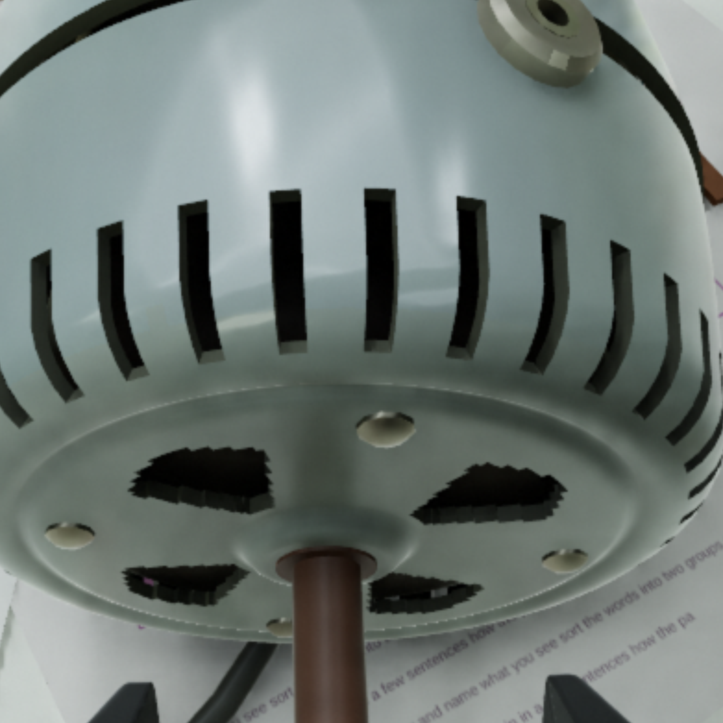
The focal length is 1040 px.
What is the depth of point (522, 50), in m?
0.10
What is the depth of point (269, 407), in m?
0.10
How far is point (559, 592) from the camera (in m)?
0.14
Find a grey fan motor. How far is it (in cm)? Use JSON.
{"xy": [191, 222], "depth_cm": 10.8}
